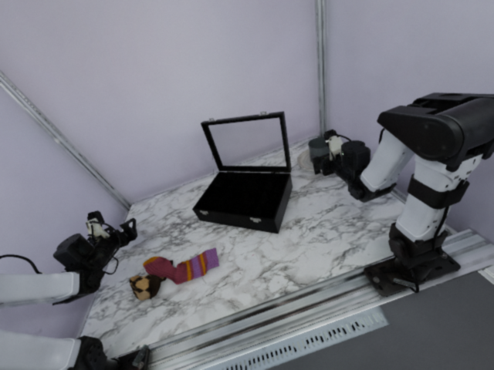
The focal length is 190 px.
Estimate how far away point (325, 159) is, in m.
0.62
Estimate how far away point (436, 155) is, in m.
0.27
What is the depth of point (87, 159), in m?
0.93
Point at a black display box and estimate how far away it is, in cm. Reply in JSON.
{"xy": [237, 137], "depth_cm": 79.5}
